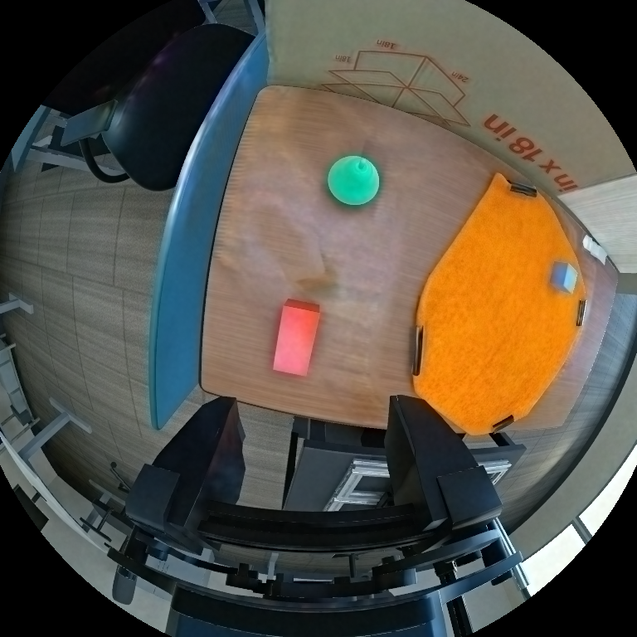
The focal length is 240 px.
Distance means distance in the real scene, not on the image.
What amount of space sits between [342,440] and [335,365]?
850mm

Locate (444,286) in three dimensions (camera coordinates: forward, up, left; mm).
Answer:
(208, 31, -120)

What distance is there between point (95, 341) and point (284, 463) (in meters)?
1.31

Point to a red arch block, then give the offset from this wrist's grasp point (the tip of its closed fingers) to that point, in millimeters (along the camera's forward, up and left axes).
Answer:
(299, 328), offset (110, 26, 13)

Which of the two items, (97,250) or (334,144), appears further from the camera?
(97,250)

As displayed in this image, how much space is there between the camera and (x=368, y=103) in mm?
161

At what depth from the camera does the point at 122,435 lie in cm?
117.9

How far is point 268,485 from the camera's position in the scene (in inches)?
48.73

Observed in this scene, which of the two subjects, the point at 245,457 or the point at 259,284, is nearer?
the point at 259,284

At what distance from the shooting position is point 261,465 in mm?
1181

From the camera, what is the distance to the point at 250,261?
0.20 meters

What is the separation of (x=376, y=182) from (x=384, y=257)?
67 mm

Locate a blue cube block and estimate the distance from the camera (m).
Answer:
[564,278], 0.178 m

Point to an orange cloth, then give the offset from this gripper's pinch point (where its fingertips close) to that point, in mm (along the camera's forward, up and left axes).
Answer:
[527, 337], offset (143, 11, -264)

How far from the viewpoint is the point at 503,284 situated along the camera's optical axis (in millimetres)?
207

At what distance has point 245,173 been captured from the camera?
0.18 m

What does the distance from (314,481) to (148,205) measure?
3.830 feet

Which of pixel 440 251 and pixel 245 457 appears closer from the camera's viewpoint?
pixel 440 251

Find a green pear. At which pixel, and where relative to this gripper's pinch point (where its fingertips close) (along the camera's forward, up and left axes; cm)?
(356, 172), offset (5.8, 13.2, -2.7)

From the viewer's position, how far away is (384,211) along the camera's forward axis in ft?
0.63

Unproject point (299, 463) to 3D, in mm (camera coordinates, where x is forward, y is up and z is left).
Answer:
(337, -230, 30)
